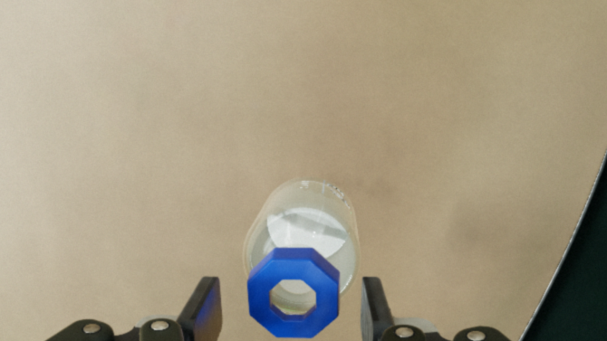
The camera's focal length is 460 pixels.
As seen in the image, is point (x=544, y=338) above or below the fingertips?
below
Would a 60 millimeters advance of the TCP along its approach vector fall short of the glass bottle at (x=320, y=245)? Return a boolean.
false
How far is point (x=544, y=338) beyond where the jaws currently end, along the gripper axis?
12.7 centimeters
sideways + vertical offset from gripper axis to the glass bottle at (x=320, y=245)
right 1.1 centimeters, up 1.1 centimeters
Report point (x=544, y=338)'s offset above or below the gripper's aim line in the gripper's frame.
down 11.2 centimeters
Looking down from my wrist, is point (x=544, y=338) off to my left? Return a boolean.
false
